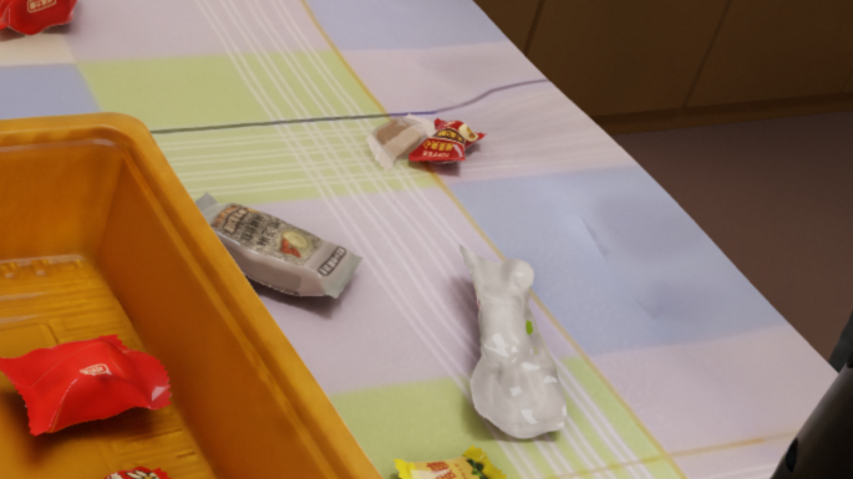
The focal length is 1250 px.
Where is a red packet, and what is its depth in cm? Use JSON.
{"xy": [121, 373], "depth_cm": 49.0}
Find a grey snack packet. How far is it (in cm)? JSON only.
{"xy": [288, 249], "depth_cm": 58.6}
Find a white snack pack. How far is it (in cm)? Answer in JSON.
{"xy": [536, 406], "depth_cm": 55.5}
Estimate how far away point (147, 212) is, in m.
0.543
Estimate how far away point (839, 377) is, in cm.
24.2
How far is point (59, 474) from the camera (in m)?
0.485
